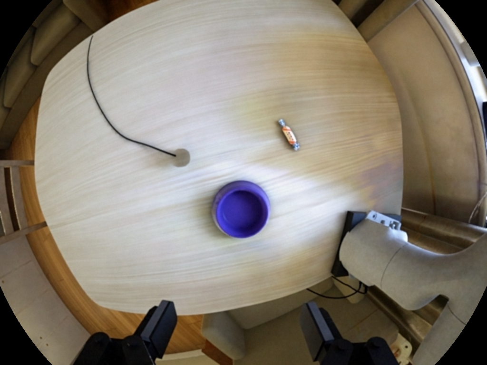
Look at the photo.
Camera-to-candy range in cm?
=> 34.9 cm.
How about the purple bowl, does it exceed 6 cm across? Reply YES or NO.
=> YES.
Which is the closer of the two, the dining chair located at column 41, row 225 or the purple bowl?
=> The purple bowl.
